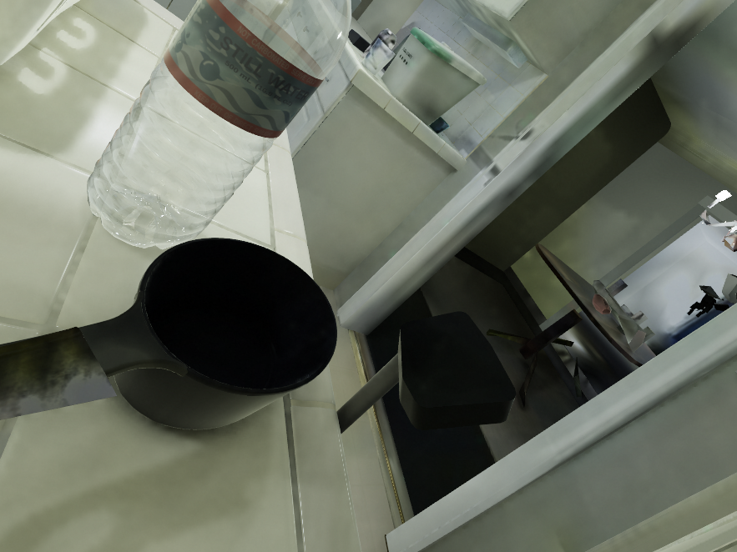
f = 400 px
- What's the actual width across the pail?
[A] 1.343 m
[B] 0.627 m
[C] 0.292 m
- [C] 0.292 m
